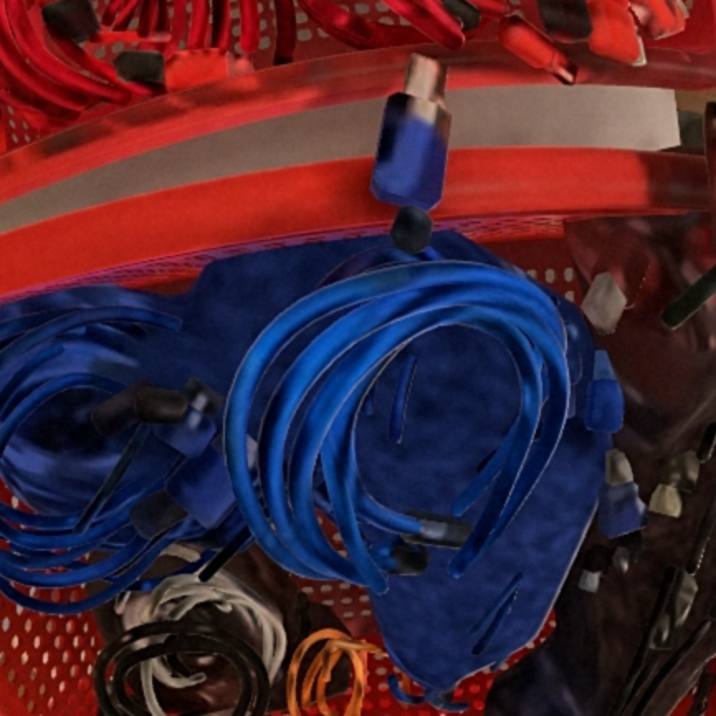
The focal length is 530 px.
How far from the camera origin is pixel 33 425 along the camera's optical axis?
11.4 cm

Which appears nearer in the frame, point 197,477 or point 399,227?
point 399,227

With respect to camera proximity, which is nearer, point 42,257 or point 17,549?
point 42,257

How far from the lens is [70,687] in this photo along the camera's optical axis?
0.454ft

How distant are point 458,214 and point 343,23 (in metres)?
0.07

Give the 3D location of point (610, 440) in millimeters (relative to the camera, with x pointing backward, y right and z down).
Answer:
(-127, 66, 20)

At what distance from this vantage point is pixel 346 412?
0.07 meters

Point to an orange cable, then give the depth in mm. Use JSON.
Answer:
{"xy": [328, 662], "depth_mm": 143}

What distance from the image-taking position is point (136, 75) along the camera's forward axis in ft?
0.29

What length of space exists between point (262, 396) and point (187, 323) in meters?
0.02

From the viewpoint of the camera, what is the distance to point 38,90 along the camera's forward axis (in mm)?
84

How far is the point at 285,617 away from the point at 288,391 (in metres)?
0.12

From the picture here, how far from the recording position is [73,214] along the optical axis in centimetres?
8.1

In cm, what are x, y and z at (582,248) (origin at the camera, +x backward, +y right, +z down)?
(-10.1, 4.6, -2.3)

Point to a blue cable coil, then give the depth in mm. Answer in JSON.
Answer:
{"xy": [457, 286], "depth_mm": 68}

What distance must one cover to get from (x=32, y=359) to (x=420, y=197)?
9.0cm

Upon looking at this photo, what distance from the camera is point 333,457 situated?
7.7 centimetres

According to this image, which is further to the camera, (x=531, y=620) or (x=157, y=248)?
(x=531, y=620)

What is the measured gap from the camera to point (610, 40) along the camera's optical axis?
0.08 m
